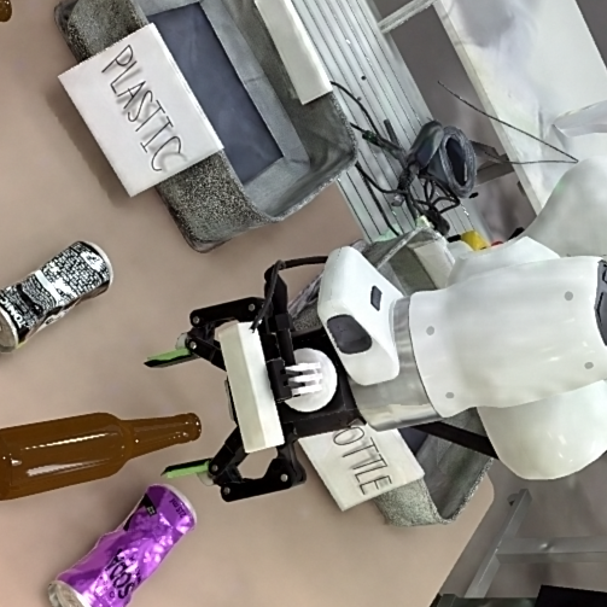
How long would a straight line from the brown glass bottle @ (62, 453) to the violet can @ (120, 550) be? Answer in metres. No need to be exact.
0.09 meters.
What's the distance to the brown glass bottle @ (62, 453) from the camera position? Answer in metres. No need to be exact.
0.63 meters.
Does the gap between the lens and point (135, 537) exceed 0.3 meters? (Y/N)
Y.
Please report the distance between the lens and the grey basket @ (217, 204). Answer in metres. No need to be exact.
0.78 meters.
Tell me the distance between the camera and the black can @ (9, 315). Answer in metres. No need to be exact.
0.62 meters.
How long would a straight line from the white paper @ (127, 77) to the grey basket @ (217, 204) be? Answer in metres. No need to be exact.
0.14 meters.
